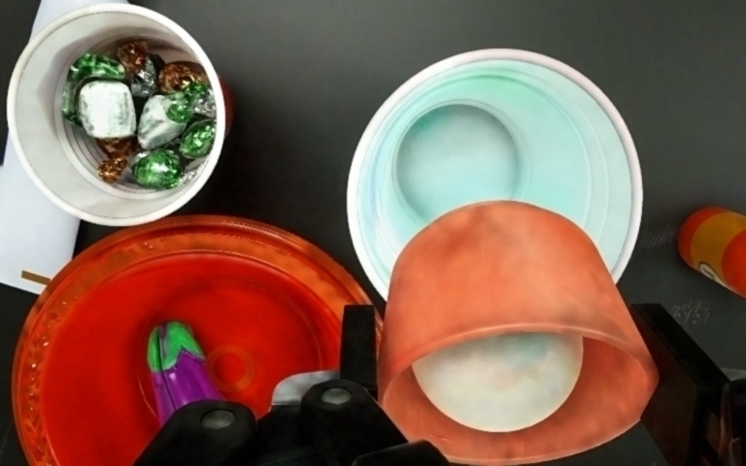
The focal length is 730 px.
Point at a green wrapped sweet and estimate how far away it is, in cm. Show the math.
Location: (176, 107)
Edges: (185, 86), (191, 117)
Span in the image = sqrt((191 - 185)^2 + (117 - 86)^2) = 32 px
Real span ≈ 1.2 cm
Distance from the camera = focal length * real span / span in the image = 730 * 1.2 / 32 = 27.4 cm
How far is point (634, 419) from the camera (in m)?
0.157
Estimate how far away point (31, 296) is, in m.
0.378
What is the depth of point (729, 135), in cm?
35.9
